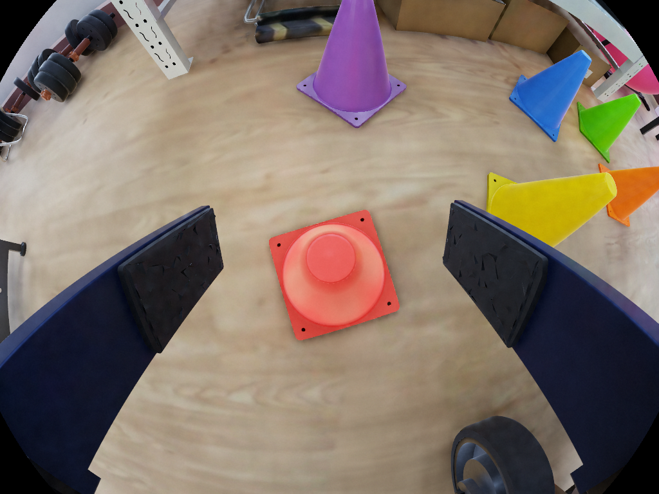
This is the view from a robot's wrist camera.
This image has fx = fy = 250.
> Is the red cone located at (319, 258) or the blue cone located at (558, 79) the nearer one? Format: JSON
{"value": "red cone"}
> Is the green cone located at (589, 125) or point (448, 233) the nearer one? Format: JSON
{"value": "point (448, 233)"}
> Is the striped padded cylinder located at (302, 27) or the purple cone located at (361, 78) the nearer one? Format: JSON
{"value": "purple cone"}
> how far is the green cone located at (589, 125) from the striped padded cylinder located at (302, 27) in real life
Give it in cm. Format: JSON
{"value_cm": 66.5}
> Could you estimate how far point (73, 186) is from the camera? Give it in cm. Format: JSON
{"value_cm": 33.9}
